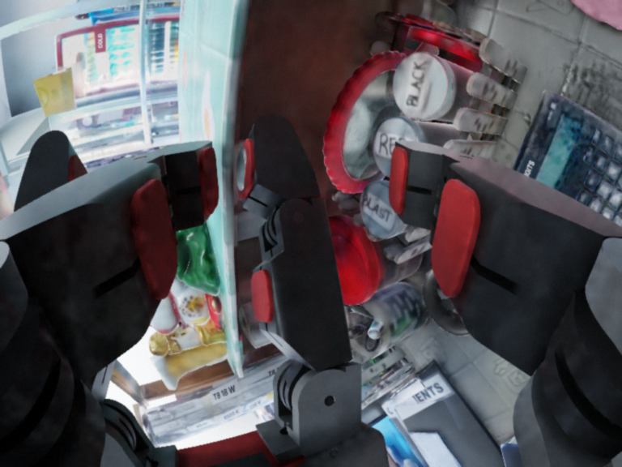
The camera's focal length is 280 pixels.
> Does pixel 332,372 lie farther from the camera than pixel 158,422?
no
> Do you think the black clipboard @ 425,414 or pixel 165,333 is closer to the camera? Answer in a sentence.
That's pixel 165,333.
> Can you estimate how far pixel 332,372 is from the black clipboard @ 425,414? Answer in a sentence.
My estimate is 430 mm.
